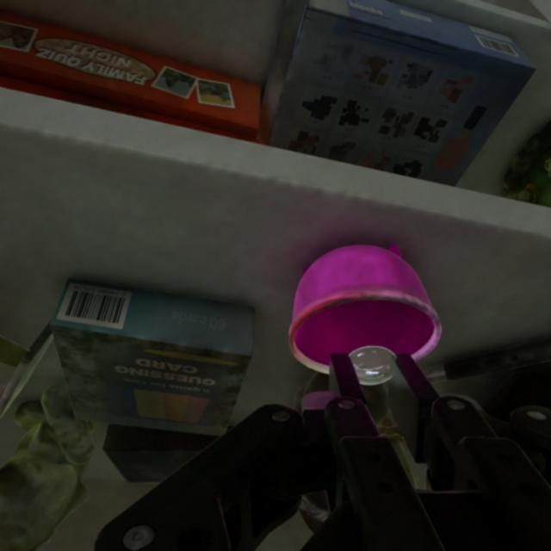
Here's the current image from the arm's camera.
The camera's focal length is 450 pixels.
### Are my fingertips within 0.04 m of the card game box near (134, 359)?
no

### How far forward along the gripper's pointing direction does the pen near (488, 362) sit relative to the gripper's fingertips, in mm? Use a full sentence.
The approach depth from the fingertips to the pen near (488, 362) is about 72 mm.

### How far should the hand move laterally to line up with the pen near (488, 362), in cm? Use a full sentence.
To line the gripper up with the pen near (488, 362), it needs to move 8.0 cm right.

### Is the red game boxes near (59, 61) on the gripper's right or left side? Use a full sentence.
To reach the red game boxes near (59, 61), the hand has to go left.

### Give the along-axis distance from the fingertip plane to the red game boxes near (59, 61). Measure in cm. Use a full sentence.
Counting only the direction the gripper points, the red game boxes near (59, 61) is ahead of the jaw tips by 22.5 cm.

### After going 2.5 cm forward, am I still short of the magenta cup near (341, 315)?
yes

